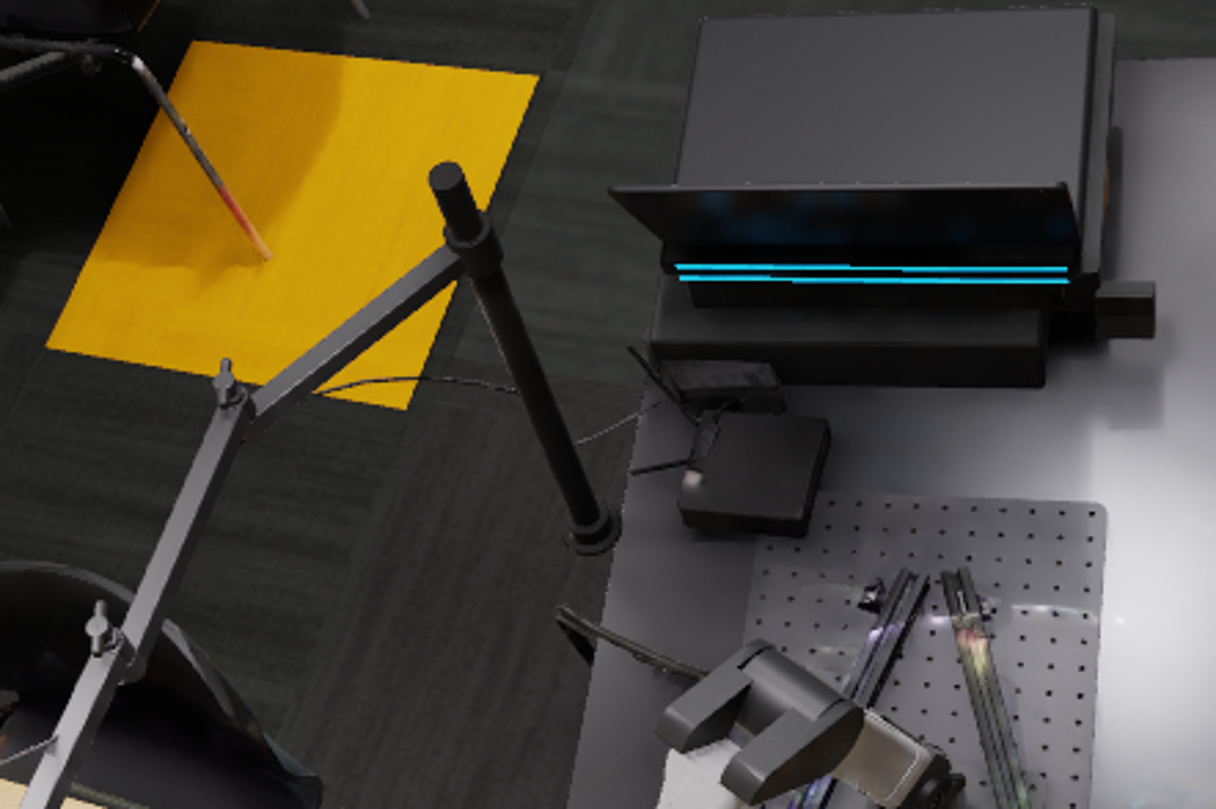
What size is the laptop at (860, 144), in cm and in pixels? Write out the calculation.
Actual span ≈ 37.0 cm
Opposite edges: (679, 144), (1089, 144)
Span in the image = 1089 − 679 = 410 px
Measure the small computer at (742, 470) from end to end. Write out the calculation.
Actual span ≈ 12.3 cm
Opposite edges: (687, 465), (819, 479)
Span in the image = √((819 − 687)² + (479 − 465)²) = 133 px
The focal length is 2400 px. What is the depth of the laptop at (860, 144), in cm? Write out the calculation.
Depth = focal length × actual span ÷ span in the image = 2400 × 37.0 ÷ 410 = 216.6 cm
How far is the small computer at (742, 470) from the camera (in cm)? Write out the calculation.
Depth = focal length × actual span ÷ span in the image = 2400 × 12.3 ÷ 133 = 222.0 cm
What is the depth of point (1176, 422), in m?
2.161
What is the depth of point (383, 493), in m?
3.352
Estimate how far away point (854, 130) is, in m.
2.230
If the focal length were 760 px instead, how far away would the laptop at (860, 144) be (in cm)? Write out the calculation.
Depth = focal length × actual span ÷ span in the image = 760 × 37.0 ÷ 410 = 68.6 cm
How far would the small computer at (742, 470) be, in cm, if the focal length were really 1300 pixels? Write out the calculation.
Depth = focal length × actual span ÷ span in the image = 1300 × 12.3 ÷ 133 = 120.2 cm
